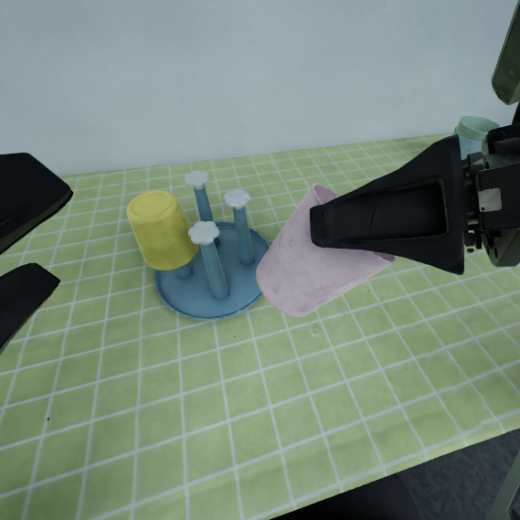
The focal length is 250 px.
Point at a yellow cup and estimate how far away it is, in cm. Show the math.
Pixel: (160, 210)
Opposite edges: (147, 191), (178, 268)
Size in pixels = √((178 − 147)² + (268 − 191)²) = 83 px
True size ≈ 10.3 cm
Depth = focal length × true size / size in pixels = 250 × 10.3 / 83 = 31.0 cm
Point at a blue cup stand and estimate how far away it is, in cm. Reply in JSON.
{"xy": [222, 250], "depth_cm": 42.1}
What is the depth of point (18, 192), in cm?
8.9
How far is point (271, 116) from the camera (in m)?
0.558
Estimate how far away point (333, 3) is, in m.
0.435
